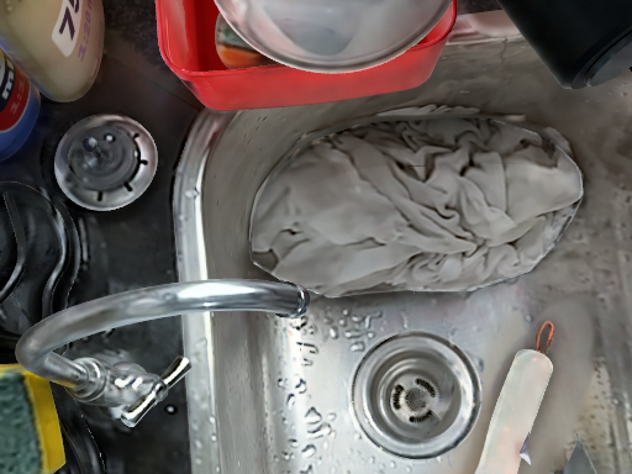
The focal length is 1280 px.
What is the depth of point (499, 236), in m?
0.986
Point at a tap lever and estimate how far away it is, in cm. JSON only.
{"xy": [136, 414], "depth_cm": 75.3}
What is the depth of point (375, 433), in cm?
101.0
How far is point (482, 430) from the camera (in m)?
1.003
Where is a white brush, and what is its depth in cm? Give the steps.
Position in the image: (512, 432)
Endpoints: (500, 393), (539, 406)
Span in the image = √((539 - 500)² + (406 - 393)²) = 41 px
Real span ≈ 3.1 cm
Distance = focal length · real span / span in the image = 1280 · 3.1 / 41 = 96.8 cm
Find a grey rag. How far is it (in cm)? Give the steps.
Position in the image: (493, 220)
Endpoints: (254, 213), (582, 198)
Span in the image = √((582 - 254)² + (213 - 198)²) = 328 px
Real span ≈ 25.3 cm
Distance = focal length · real span / span in the image = 1280 · 25.3 / 328 = 98.7 cm
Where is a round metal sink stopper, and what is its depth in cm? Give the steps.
Position in the image: (89, 158)
Endpoints: (59, 184), (152, 138)
Span in the image = √((152 - 59)² + (184 - 138)²) = 104 px
Real span ≈ 6.9 cm
Distance = focal length · real span / span in the image = 1280 · 6.9 / 104 = 84.9 cm
